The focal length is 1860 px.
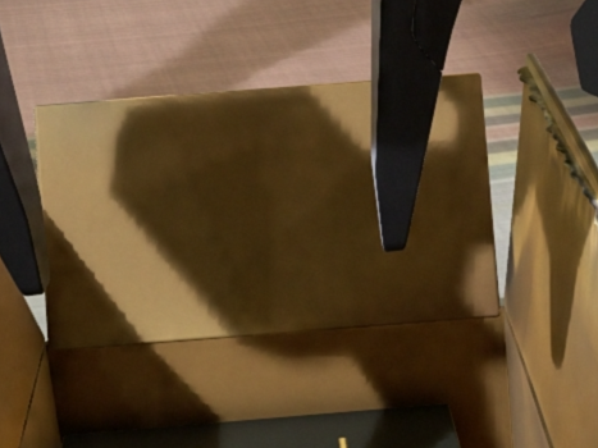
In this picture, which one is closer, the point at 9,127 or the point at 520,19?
the point at 9,127

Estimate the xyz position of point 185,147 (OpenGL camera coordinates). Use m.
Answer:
(-0.028, 0.019, -0.457)

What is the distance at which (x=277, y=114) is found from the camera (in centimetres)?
45.8

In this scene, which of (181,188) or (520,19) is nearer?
(181,188)

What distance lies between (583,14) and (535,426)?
181 mm

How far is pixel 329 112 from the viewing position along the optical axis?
0.46 m

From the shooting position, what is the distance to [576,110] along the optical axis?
775 mm

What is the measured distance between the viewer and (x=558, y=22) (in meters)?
0.89

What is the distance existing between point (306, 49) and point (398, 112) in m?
0.57

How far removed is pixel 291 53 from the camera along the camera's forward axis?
0.88 metres

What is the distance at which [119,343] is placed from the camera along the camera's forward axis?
452mm

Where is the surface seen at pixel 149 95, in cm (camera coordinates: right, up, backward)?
(-6.6, 5.7, -82.6)

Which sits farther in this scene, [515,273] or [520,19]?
[520,19]

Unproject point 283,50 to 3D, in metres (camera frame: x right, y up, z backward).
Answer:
(-0.007, 0.082, -0.883)

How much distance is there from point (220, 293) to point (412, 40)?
0.15 m

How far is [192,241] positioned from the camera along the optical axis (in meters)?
0.46

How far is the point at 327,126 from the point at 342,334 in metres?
0.05

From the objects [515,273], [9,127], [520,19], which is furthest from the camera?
[520,19]

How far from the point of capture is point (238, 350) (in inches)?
17.89

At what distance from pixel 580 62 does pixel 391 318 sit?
0.14 meters

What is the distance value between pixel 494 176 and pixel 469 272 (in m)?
0.25

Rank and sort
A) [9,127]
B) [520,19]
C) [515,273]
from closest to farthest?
[9,127] < [515,273] < [520,19]

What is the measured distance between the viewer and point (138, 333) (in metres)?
0.45
